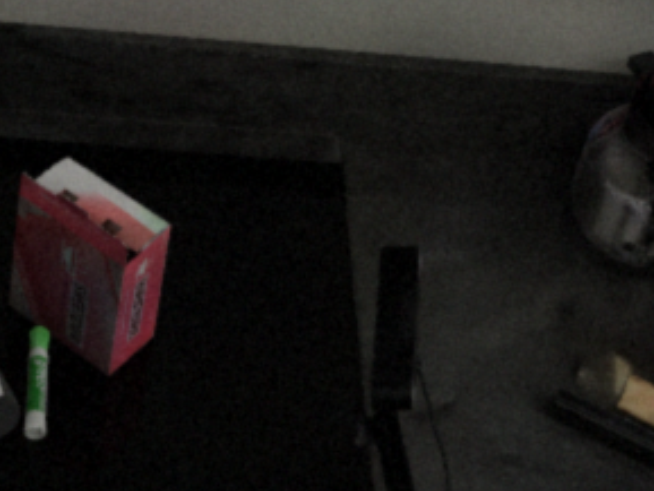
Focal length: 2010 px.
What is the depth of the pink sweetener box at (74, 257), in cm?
186.6
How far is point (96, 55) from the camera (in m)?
2.003
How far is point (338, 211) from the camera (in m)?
2.026
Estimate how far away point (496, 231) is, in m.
2.039
